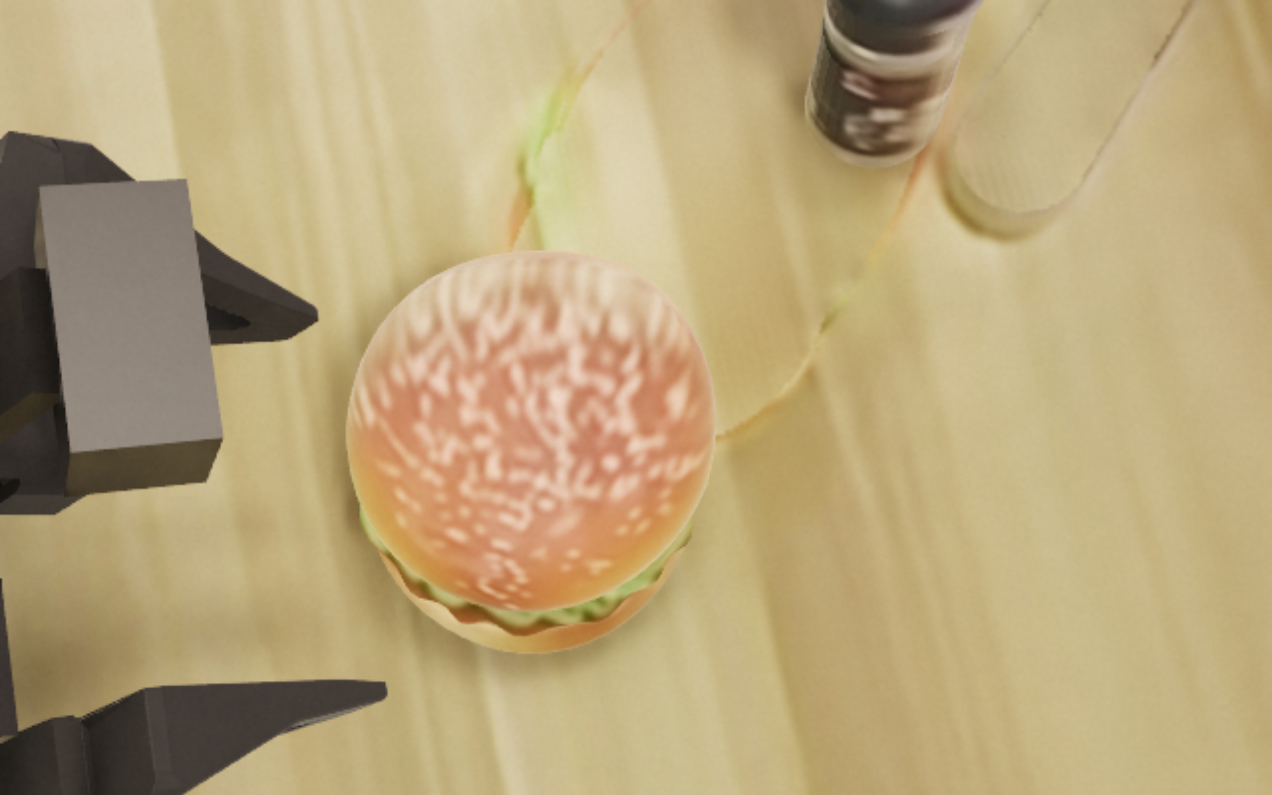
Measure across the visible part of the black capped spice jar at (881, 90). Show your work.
Real size ≈ 4.0 cm
Endpoints: (810, 75), (945, 105)
Size in pixels = √((945 − 810)² + (105 − 75)²) = 138 px
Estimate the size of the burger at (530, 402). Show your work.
Real size ≈ 10.9 cm
Endpoints: (530, 250), (530, 653)
Size in pixels = 653 − 250 = 403 px
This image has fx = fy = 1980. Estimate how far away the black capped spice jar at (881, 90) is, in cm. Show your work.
Depth = focal length × real size / size in pixels = 1980 × 4.0 / 138 = 57.4 cm
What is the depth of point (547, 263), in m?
0.50
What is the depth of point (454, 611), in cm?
50.8
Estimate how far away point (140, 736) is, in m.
0.35
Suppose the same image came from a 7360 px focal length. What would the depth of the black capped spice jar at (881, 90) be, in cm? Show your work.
Depth = focal length × real size / size in pixels = 7360 × 4.0 / 138 = 213.3 cm
